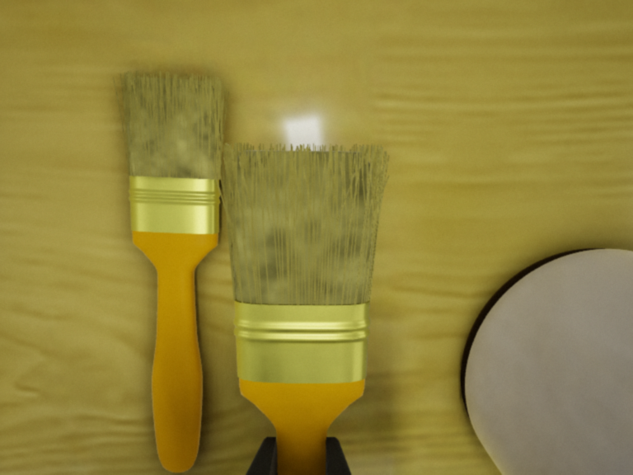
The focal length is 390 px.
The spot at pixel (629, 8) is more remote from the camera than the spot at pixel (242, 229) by 7 cm.
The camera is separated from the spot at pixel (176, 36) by 16 cm.
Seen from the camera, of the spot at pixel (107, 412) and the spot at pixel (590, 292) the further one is the spot at pixel (107, 412).
